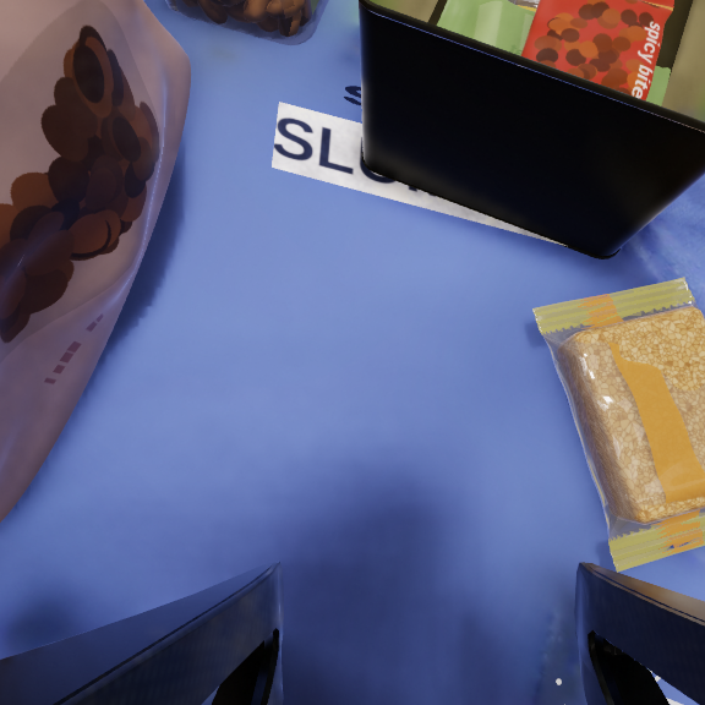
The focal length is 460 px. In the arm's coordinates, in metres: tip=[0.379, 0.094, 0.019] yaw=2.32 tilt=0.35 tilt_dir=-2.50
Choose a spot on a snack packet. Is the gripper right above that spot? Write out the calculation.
Snack packet: pixel (651, 473)
Where the gripper would land: (398, 530)
Error right in the image ≈ 0.087 m
Error up in the image ≈ 0.022 m
Image right, in the arm's axes = (cos(yaw), sin(yaw)) = (cos(2.32), sin(2.32)) = (-0.681, 0.732)
Image up, in the arm's axes = (-sin(yaw), cos(yaw)) = (-0.732, -0.681)
Move = error right × image right + error up × image up = 0.087 × (-0.681, 0.732) + 0.022 × (-0.732, -0.681) = (-0.075, 0.049) m
Target = tip + move = (0.379, 0.094) + (-0.075, 0.049) = (0.304, 0.143) m
Length of the move = √((-0.075)² + 0.049²) = 0.090 m
Lined up (within 0.02 m)? 0.090 ≥ 0.02, so no
